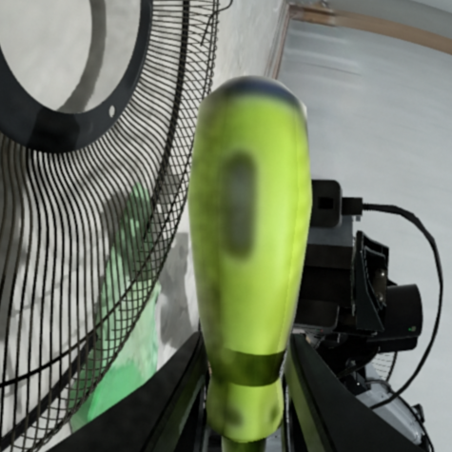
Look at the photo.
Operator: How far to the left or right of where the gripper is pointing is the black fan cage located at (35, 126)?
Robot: 88 millimetres left
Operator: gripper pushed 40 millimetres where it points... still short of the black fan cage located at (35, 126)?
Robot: Yes
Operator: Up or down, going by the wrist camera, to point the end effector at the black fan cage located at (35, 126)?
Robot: Up
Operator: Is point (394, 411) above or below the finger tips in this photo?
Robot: Below
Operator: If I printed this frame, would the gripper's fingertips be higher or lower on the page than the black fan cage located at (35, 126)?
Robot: Lower
